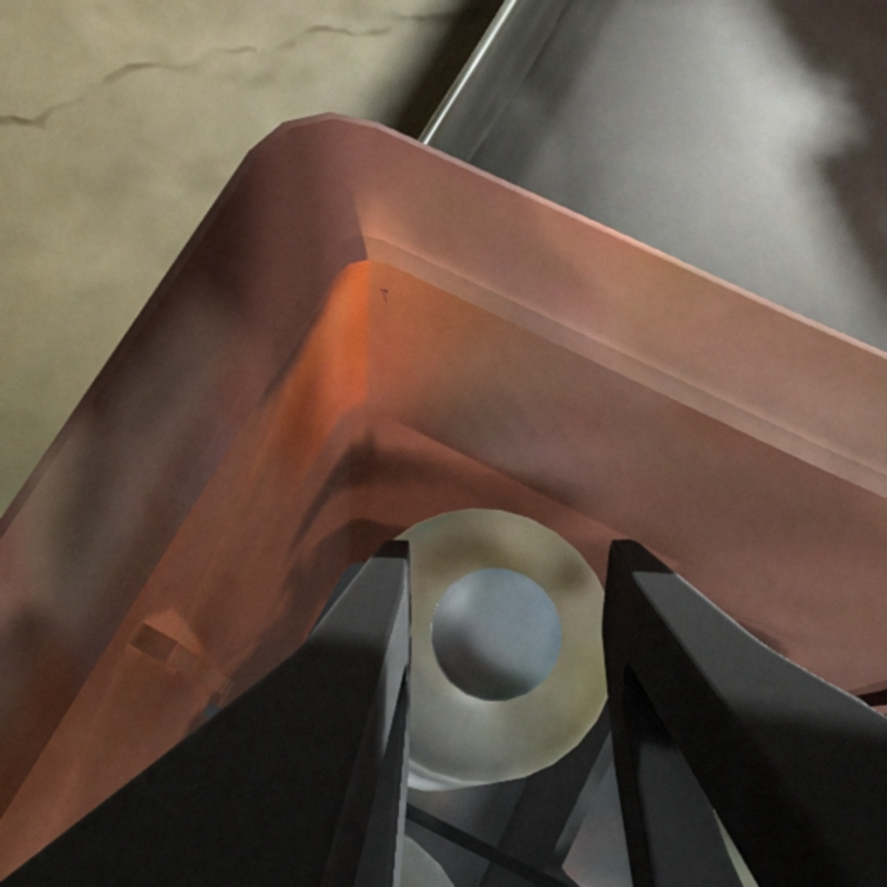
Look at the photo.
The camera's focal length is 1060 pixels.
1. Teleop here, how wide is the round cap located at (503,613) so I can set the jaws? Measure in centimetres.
1.6 centimetres
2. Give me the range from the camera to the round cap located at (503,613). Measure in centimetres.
12.8 centimetres
